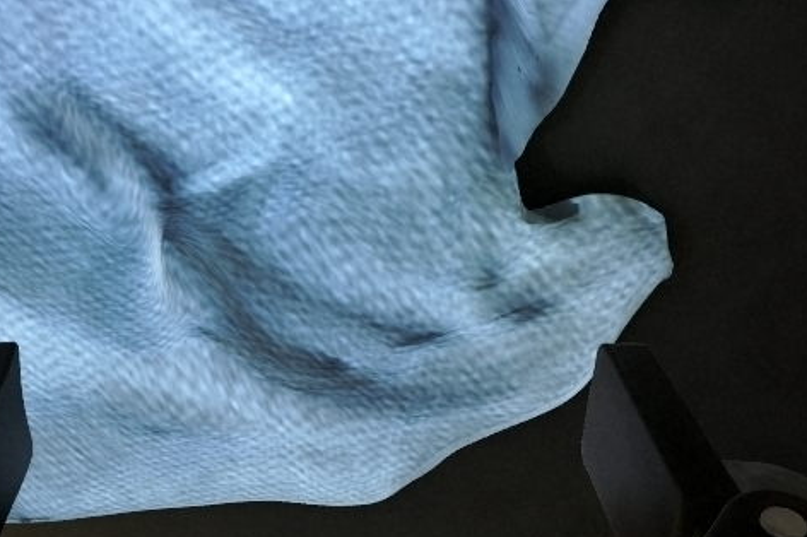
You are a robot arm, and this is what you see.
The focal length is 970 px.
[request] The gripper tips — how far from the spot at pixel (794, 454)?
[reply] 12.1 inches.
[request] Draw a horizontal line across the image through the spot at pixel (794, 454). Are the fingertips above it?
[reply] Yes.
